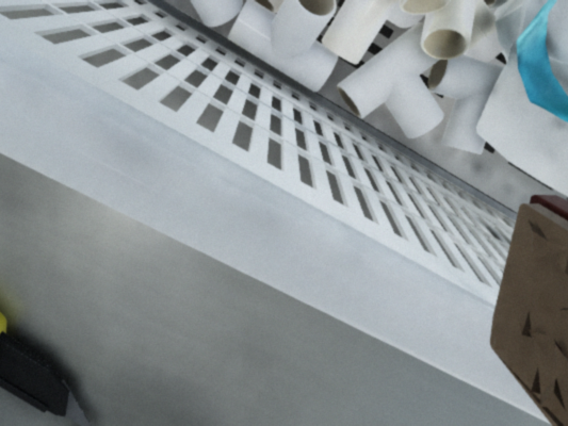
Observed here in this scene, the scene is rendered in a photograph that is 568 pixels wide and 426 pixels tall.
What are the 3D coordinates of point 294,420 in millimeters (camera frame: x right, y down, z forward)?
(6, 110, 266)

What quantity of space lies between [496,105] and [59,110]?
179 mm

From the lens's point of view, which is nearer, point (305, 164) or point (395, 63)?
point (395, 63)

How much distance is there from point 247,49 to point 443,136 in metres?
0.10

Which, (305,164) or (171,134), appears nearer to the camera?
(171,134)

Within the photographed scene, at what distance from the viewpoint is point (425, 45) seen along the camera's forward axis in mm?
198

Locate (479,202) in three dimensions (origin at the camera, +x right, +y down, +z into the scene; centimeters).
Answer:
(9.2, -0.5, 23.9)

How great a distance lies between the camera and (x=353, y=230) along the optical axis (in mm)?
105

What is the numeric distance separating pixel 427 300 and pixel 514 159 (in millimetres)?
131

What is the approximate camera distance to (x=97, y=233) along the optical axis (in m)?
0.23

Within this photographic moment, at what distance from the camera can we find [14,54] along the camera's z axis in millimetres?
84

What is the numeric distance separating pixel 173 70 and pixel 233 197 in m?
0.06

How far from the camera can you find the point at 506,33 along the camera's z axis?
0.20 m

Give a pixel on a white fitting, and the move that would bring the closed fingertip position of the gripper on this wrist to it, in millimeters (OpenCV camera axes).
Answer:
(402, 72), offset (56, -66, 140)

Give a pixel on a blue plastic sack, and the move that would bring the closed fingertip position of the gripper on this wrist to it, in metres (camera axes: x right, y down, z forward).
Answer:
(532, 41), offset (0.083, -0.061, 0.089)

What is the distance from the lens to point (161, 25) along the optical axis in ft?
0.57

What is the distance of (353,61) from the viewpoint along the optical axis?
20.3cm

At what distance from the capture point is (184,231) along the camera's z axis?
0.09m

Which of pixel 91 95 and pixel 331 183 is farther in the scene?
pixel 331 183
